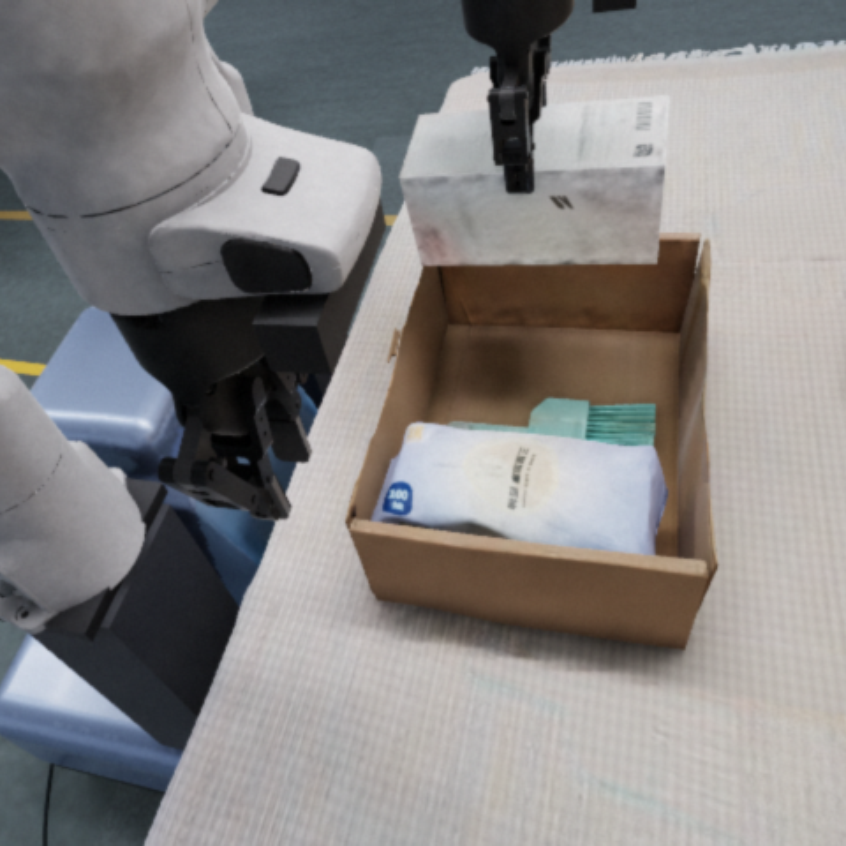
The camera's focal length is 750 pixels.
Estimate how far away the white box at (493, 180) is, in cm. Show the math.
True size ≈ 20.1 cm
Edges: (400, 182), (664, 179)
Size in the image = √((664 - 400)² + (182 - 179)²) = 264 px
Depth = focal length × true size / size in the image = 750 × 20.1 / 264 = 57.1 cm
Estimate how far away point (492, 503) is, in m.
0.573
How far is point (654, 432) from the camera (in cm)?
69.3
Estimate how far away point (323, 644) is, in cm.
64.3
